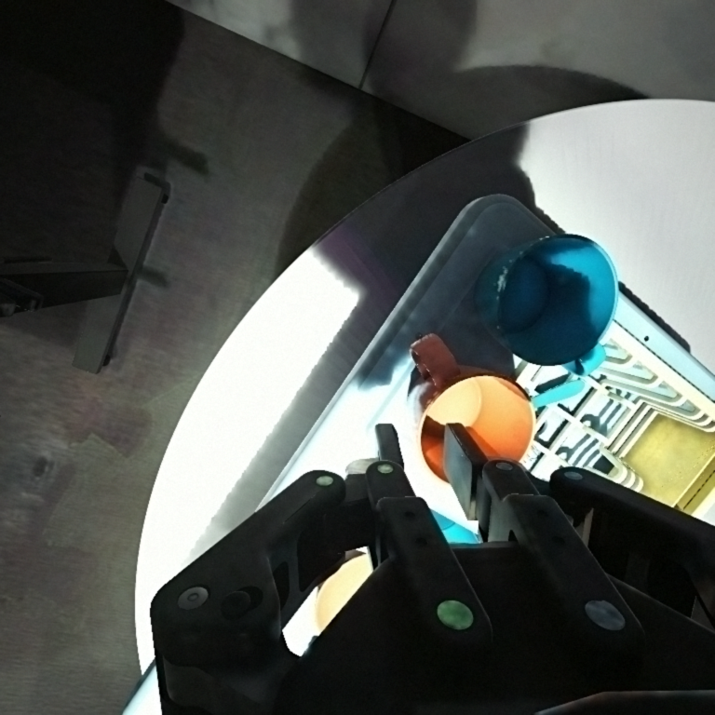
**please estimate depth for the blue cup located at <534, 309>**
22.0 cm

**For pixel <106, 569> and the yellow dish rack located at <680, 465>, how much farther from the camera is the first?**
117.2 cm

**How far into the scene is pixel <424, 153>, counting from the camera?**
128.8 cm

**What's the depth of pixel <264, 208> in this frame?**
125.3 cm

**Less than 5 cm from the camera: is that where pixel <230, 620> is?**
no

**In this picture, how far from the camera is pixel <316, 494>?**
11.1 cm

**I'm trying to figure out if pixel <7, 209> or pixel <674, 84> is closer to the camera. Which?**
pixel <674, 84>

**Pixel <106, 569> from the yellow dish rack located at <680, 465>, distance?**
175.0 cm

